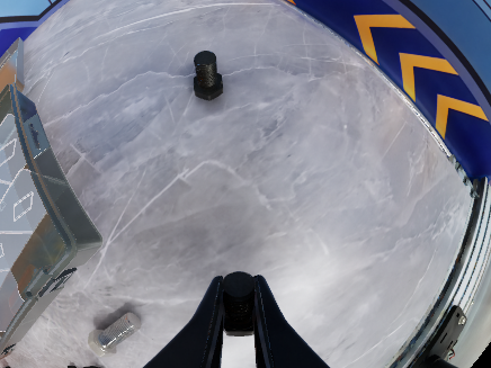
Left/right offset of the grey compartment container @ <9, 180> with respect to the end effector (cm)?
23.8 cm left

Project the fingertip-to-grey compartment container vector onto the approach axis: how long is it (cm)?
approximately 4.8 cm

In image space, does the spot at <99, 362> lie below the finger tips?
yes

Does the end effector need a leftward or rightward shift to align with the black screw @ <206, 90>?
left

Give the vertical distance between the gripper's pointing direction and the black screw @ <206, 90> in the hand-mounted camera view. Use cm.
8.3 cm up

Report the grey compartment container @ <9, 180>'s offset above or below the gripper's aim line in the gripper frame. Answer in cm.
2.3 cm up

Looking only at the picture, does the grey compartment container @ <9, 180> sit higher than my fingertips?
yes

